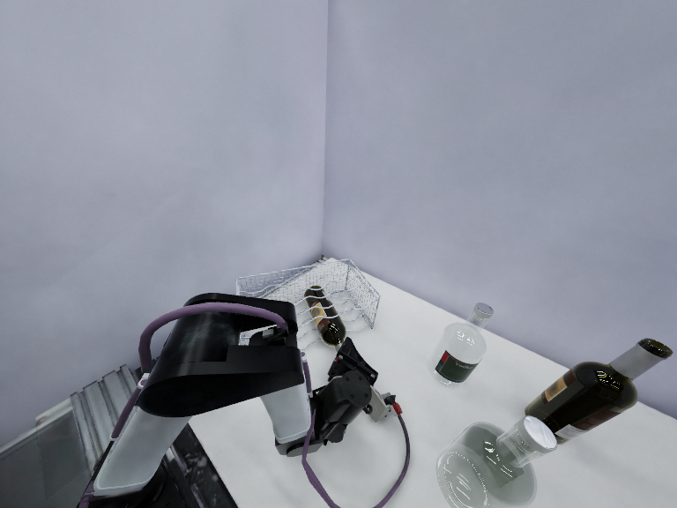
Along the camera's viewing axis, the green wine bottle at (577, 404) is 0.37 m out.
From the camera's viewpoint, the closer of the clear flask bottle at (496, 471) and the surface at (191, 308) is the surface at (191, 308).
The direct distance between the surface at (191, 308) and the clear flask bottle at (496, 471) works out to 0.43 m.
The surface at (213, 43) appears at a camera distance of 0.42 m.
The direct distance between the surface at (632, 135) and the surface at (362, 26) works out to 0.67 m.
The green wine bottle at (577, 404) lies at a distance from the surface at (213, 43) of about 1.01 m.
